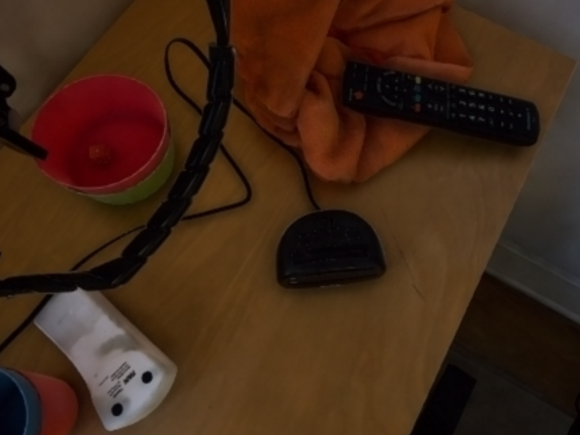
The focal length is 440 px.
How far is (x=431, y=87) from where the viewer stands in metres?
0.436

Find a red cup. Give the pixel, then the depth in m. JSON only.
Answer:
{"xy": [63, 416], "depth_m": 0.337}

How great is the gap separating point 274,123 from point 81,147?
193 mm

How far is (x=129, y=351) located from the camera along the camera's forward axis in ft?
1.173

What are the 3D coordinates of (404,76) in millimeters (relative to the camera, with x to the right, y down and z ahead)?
(114, -140, 437)

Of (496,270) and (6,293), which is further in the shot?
(496,270)

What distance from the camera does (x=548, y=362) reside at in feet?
3.659

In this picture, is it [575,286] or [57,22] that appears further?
[575,286]

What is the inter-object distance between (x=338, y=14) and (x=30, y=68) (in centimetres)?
32.7

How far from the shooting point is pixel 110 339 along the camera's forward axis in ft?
1.217

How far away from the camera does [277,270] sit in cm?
39.1

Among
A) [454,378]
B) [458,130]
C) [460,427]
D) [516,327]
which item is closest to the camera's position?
[458,130]

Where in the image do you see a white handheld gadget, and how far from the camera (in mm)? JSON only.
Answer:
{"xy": [125, 377], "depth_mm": 350}

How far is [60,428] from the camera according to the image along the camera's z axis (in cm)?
33.4

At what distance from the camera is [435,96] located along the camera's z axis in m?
0.435

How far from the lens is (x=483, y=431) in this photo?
3.471 ft

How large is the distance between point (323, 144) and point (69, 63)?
326 millimetres

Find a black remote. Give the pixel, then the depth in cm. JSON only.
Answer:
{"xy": [386, 99], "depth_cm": 42.3}

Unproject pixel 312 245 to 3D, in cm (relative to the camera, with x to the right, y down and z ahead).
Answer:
(2.0, 2.5, 38.6)

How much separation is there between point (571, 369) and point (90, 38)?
1275mm

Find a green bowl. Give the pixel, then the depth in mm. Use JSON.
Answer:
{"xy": [136, 193], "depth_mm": 414}
